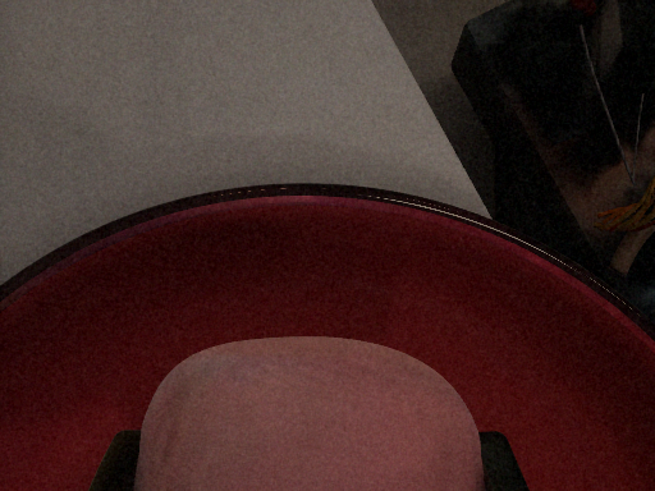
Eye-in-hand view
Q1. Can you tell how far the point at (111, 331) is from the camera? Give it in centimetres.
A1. 21.2 cm.

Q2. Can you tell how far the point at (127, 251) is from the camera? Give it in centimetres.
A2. 19.2 cm.

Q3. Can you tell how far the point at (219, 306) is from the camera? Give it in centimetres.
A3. 21.7 cm.

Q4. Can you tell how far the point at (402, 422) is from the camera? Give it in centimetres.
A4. 12.7 cm.

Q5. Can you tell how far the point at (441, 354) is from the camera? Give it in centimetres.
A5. 21.8 cm.

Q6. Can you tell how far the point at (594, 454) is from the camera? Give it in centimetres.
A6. 21.3 cm.

